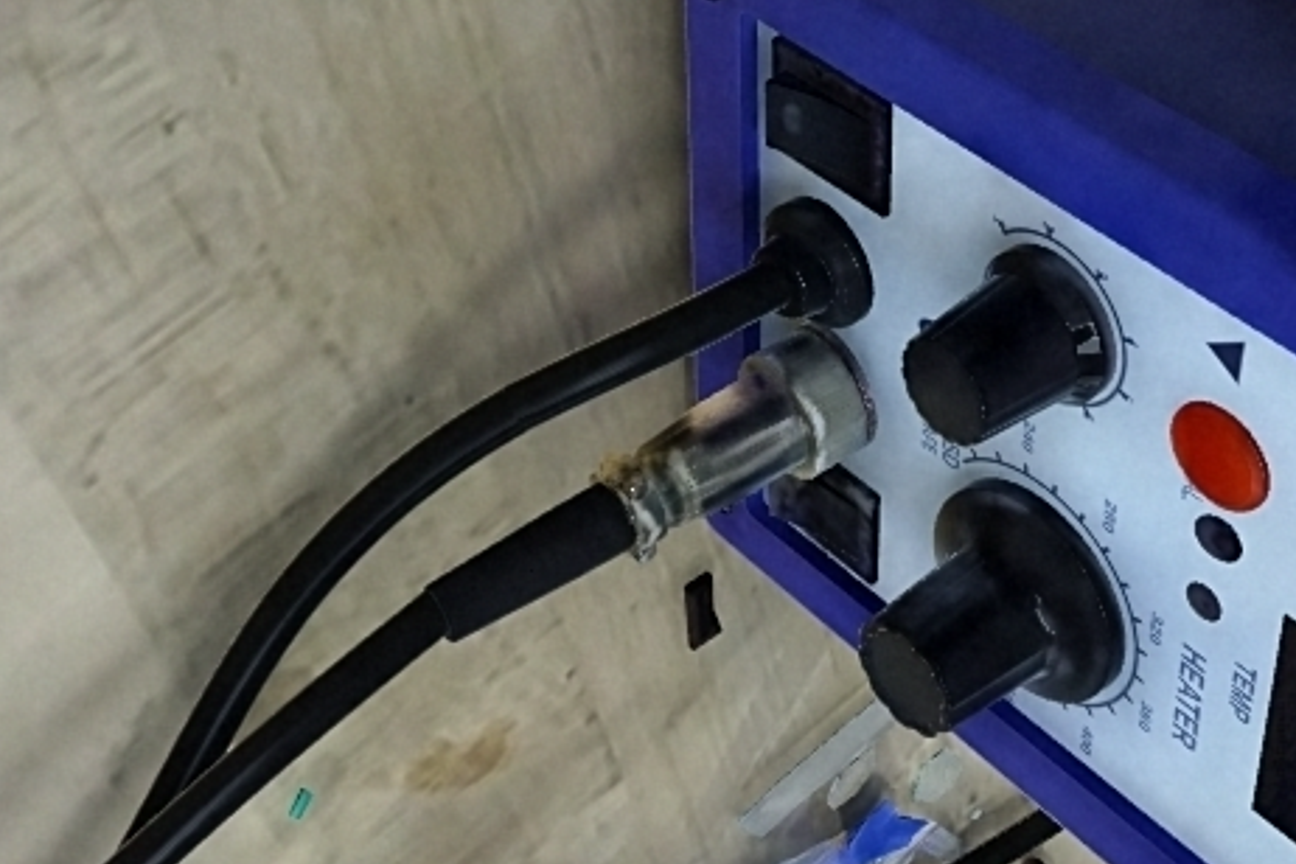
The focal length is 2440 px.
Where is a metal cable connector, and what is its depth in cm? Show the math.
Position in the image: (803, 391)
Edge pixels: (440, 605), (852, 377)
Apparent span = √((852 − 440)² + (605 − 377)²) = 471 px
True span ≈ 5.5 cm
Distance = focal length × true span ÷ apparent span = 2440 × 5.5 ÷ 471 = 28.5 cm
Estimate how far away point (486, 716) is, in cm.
33.3
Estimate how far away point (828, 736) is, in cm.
39.8
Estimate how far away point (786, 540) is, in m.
0.317
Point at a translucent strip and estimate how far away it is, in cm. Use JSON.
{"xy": [803, 778], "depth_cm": 39.1}
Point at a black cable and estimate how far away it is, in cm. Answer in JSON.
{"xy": [301, 587], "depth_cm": 27.8}
